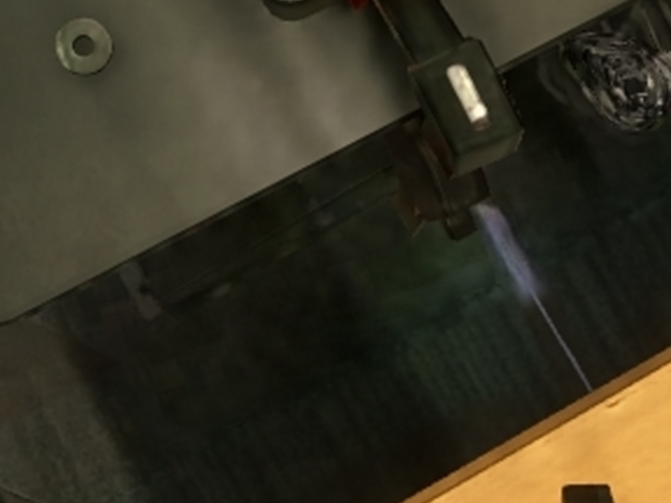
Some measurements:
the washer at (64, 50) depth (from camera):
37.6 centimeters
the spot at (241, 96) camera distance:
37.7 centimeters
sensor-to-spot at (187, 476) distance:
119.9 centimeters
measured depth of the spot at (5, 261):
37.2 centimeters
